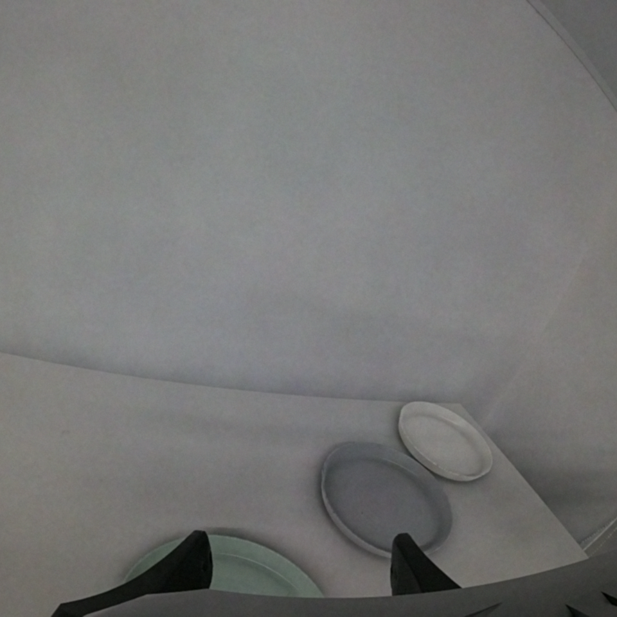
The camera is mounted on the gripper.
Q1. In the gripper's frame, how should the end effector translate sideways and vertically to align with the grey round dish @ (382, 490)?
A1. 3.4 in to the right; 6.8 in down

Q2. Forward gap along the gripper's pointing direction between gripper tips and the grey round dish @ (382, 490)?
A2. approximately 12.6 in

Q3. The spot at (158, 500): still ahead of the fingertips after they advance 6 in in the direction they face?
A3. yes

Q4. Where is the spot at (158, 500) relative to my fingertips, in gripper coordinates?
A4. 6.1 in to the left; 4.6 in down; 7.6 in forward

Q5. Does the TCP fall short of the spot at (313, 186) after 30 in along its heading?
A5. no

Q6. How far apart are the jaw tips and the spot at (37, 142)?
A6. approximately 16.7 in

